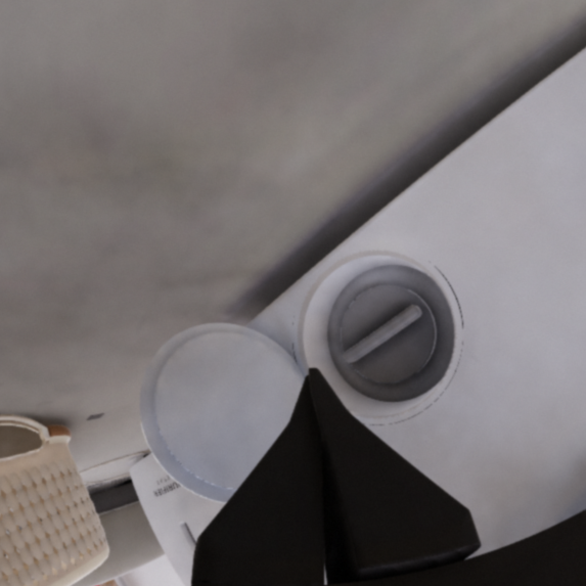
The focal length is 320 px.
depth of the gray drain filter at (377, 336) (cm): 19
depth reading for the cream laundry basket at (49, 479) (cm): 21
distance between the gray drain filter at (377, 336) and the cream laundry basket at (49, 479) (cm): 33
